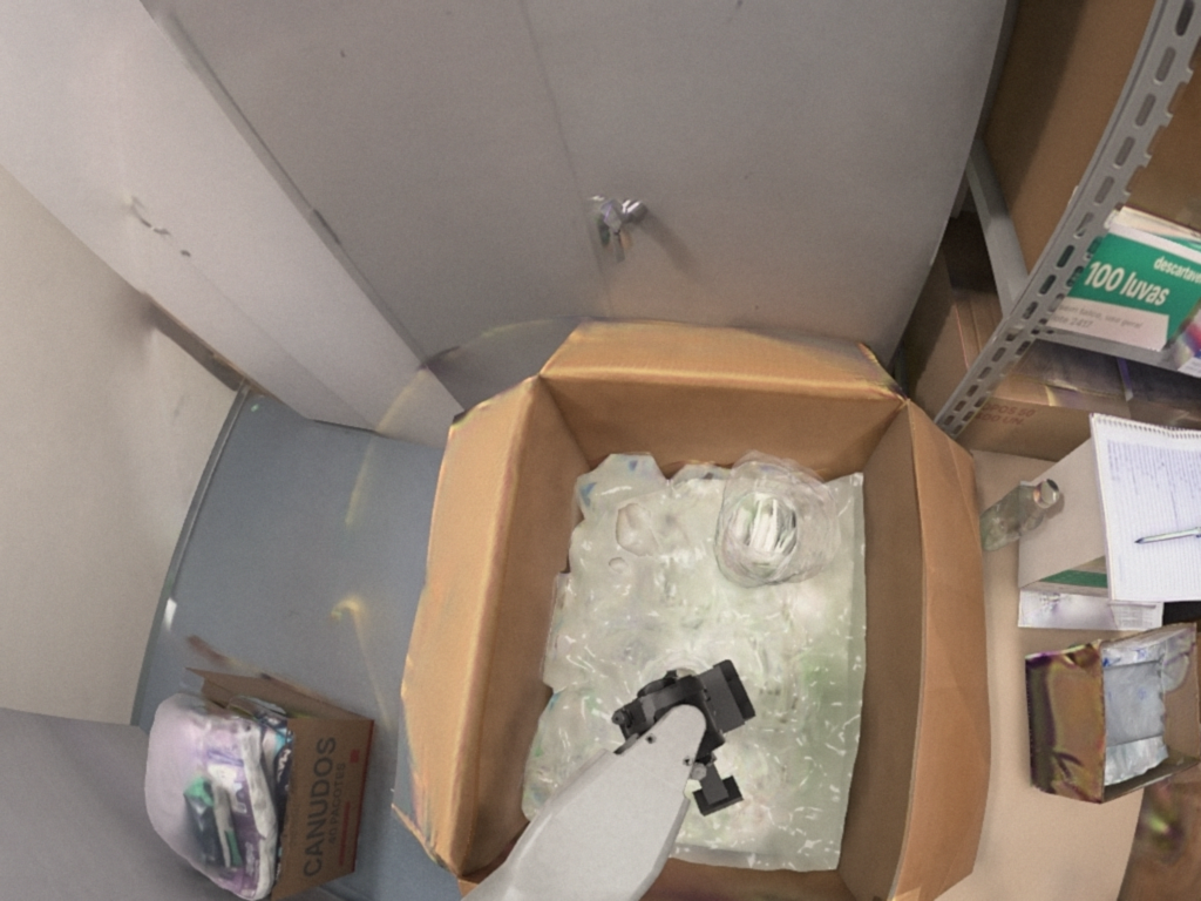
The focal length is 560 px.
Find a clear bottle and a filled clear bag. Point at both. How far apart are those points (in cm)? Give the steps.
Clear bottle: pixel (998, 532), depth ≈ 58.1 cm
Filled clear bag: pixel (748, 534), depth ≈ 66.0 cm
Gap in the image plane ≈ 32.8 cm
Depth gap = 66.0 - 58.1 = 7.9 cm
Distance = sqrt(gap in the image plane^2 + depth gap^2) = sqrt(32.8^2 + 7.9^2) = 33.7 cm
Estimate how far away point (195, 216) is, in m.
0.766
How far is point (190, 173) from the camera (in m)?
0.651
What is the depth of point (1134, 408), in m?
0.512
